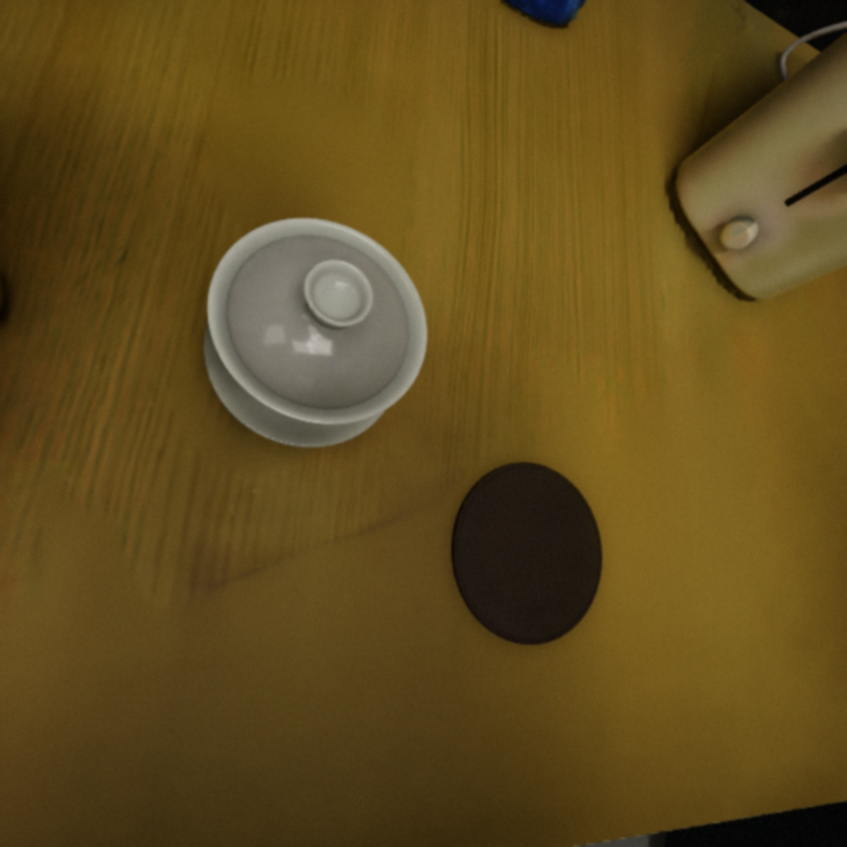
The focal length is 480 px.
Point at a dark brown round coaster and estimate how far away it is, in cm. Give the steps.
Position in the image: (543, 559)
Edges: (526, 462), (526, 644)
Size in pixels = 644 - 462 = 182 px
Real size ≈ 9.9 cm
Depth = focal length * real size / size in pixels = 480 * 9.9 / 182 = 26.1 cm
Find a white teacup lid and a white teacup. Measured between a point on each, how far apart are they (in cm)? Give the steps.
White teacup lid: at (328, 309), depth ≈ 17.7 cm
White teacup: at (228, 352), depth ≈ 17.7 cm
Gap across the image ≈ 4.0 cm
Depth gap = 17.7 - 17.7 = 0.0 cm
Straight-line distance = sqrt(gap across the image^2 + depth gap^2) = sqrt(4.0^2 + 0.0^2) = 4.0 cm
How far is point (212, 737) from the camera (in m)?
0.20
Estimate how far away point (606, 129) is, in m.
0.38
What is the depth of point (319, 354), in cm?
18.1
